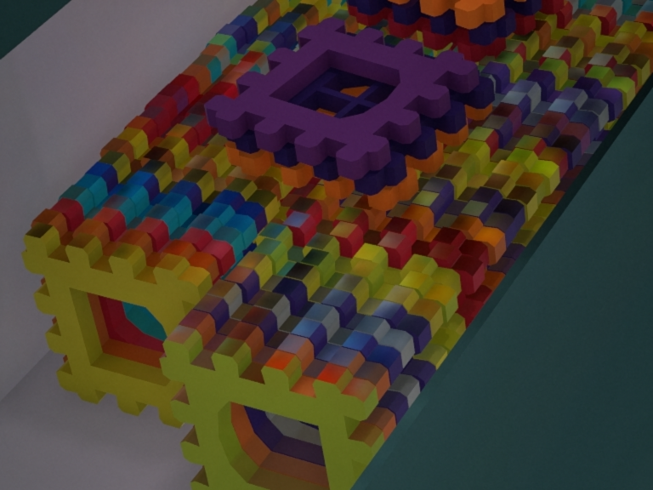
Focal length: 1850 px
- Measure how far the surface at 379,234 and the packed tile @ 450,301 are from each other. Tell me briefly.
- The distance is about 32 mm.
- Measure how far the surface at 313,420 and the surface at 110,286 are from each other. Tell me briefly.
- The distance is about 66 mm.
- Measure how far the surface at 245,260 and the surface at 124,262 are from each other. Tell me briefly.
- The distance is about 27 mm.
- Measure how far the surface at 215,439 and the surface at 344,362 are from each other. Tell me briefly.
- The distance is about 41 mm.
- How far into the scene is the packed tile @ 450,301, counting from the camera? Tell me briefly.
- Looks like 376 mm.
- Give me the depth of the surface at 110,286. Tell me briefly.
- 406 mm.
